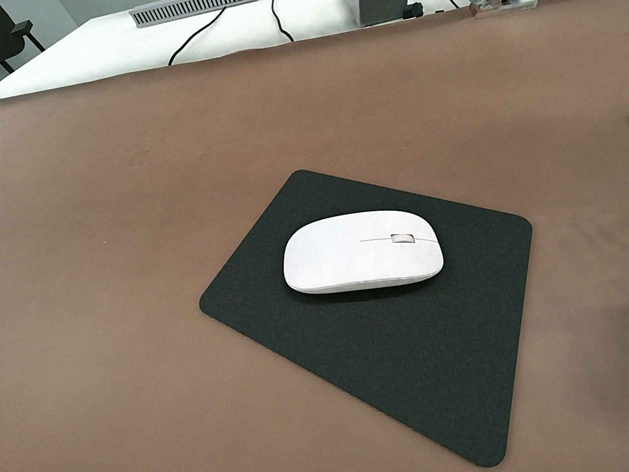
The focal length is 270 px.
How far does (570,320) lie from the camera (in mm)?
161

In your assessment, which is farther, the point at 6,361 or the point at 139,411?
the point at 6,361

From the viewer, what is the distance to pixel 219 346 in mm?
190

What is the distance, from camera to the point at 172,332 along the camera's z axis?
20.3cm

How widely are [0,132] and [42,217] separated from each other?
13.93 inches

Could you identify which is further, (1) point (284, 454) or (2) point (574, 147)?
(2) point (574, 147)

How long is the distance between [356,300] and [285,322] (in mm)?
52

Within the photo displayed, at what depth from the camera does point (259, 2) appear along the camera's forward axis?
29.74 inches

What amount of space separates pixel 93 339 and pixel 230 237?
0.424 feet

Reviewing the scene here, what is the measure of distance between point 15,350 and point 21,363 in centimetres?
1.7

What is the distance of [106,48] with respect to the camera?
0.758 m

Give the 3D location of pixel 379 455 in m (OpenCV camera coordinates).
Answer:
(0.034, 0.114, 0.141)

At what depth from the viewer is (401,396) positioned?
152 mm

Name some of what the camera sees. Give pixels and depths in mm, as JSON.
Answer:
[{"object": "white mouse", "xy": [321, 249], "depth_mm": 191}]

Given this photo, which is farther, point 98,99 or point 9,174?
point 98,99

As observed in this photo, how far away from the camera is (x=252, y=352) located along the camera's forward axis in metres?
0.183

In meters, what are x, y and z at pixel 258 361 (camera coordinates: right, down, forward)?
(-0.037, 0.083, 0.179)

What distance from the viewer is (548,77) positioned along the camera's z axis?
0.301 metres
